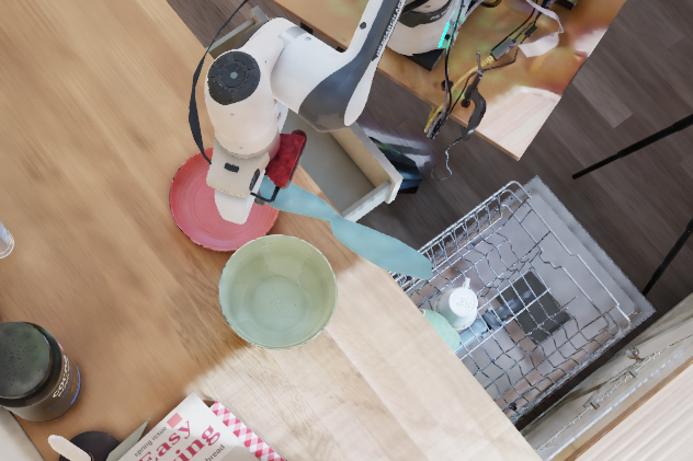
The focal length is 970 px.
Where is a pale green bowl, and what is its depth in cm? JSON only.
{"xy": [258, 300], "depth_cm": 166.5}
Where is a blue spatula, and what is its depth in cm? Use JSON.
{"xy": [354, 232], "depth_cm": 150.5}
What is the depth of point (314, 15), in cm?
198.1
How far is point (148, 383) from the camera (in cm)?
163.4
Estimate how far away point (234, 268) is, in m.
1.63
